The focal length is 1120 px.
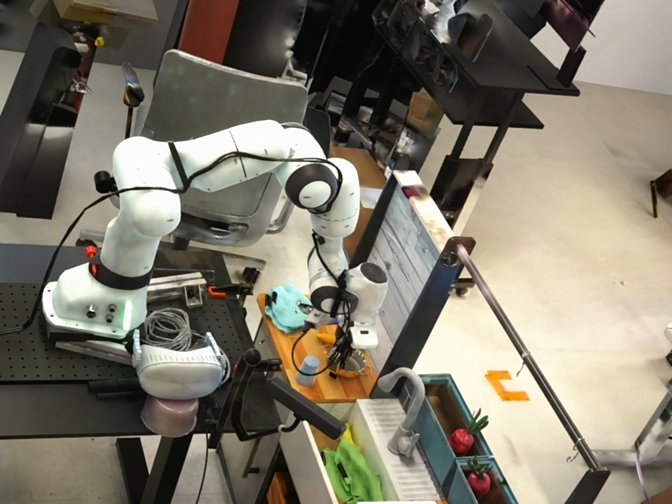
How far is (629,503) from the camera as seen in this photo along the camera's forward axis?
366.1 centimetres

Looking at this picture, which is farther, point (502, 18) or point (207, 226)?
point (502, 18)

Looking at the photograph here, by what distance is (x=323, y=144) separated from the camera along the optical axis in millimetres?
3365

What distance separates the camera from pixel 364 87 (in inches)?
172.86

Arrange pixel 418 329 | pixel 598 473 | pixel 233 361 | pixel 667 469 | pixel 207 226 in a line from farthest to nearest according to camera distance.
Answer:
pixel 667 469 → pixel 207 226 → pixel 418 329 → pixel 233 361 → pixel 598 473

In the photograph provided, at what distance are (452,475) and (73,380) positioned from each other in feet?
2.852

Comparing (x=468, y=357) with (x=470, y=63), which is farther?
(x=468, y=357)

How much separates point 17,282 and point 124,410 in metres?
0.435

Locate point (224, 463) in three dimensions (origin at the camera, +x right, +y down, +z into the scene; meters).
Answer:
(-0.323, 0.611, 3.230)

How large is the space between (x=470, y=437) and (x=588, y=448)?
48.5 centimetres

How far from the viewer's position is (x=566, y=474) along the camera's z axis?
368.1 centimetres

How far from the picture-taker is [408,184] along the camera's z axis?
2.755 m

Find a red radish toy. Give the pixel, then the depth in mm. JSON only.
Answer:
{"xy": [478, 482], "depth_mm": 2440}

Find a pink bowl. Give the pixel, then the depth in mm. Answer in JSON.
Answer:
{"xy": [162, 420], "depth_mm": 2269}

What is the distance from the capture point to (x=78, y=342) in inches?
93.10

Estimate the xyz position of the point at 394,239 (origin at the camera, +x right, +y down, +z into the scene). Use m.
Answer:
(0.149, -0.031, 2.833)

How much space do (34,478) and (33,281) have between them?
2.408ft

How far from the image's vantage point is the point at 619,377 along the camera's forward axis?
420.8cm

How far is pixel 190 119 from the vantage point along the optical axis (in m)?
3.132

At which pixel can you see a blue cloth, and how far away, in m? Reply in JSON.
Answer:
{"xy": [283, 298], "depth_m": 2.989}

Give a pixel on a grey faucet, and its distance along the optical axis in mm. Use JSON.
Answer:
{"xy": [390, 380], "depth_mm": 2627}
